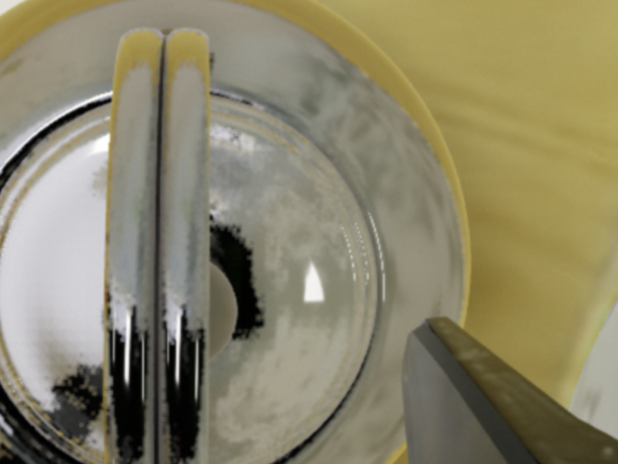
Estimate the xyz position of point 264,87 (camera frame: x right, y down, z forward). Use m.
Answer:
(-0.008, -0.027, 0.230)

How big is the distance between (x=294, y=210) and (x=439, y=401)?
0.10 m

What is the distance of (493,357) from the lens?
12.8 cm

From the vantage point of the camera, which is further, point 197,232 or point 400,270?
point 400,270

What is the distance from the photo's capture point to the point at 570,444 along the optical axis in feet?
0.34

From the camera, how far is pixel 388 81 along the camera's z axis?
0.25 m

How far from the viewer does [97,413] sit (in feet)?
0.75

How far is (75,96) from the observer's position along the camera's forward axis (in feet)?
0.74

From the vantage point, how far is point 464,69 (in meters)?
0.32

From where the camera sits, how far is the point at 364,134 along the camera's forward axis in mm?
237

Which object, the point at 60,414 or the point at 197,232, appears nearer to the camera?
the point at 197,232

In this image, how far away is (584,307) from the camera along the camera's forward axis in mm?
327

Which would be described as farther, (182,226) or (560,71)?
(560,71)

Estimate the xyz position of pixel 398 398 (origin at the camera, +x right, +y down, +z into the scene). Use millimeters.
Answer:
(18, 33, 247)

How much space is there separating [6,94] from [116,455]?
95mm

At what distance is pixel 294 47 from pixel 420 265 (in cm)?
4.9
